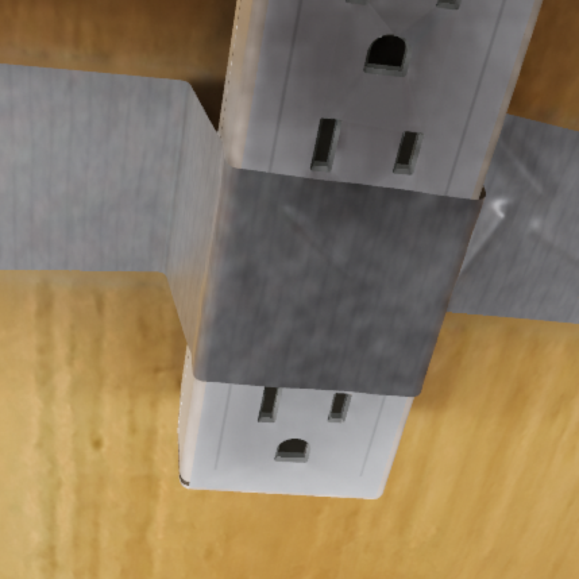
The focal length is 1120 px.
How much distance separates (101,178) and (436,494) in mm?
118

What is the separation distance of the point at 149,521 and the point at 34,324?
66 mm

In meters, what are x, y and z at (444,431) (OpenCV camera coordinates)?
(0.035, 0.032, 0.254)

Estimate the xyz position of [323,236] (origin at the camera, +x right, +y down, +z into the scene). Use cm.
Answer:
(0.5, -0.8, 17.8)

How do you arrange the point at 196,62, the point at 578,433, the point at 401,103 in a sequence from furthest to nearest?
the point at 578,433 → the point at 196,62 → the point at 401,103

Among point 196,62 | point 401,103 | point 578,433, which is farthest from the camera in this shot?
point 578,433

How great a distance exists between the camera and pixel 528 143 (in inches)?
7.98

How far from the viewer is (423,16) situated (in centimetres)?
15.4

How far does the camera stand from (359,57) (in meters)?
0.16

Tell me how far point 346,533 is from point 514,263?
8.9cm

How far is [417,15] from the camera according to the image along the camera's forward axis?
0.503 feet

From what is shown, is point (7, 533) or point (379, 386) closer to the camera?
point (379, 386)

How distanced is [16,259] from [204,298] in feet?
0.15

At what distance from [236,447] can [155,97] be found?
0.07 m

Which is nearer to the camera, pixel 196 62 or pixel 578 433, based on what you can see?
pixel 196 62

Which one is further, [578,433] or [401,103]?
[578,433]

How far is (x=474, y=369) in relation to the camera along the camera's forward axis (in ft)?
0.79

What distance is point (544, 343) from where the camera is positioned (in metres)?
0.24

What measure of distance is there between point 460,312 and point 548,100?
0.168ft

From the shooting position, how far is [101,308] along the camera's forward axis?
222 mm

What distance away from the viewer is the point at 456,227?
0.18 m

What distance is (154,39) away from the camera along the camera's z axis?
0.18m

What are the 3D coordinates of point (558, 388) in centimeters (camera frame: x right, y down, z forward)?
(5.9, 2.2, 24.7)
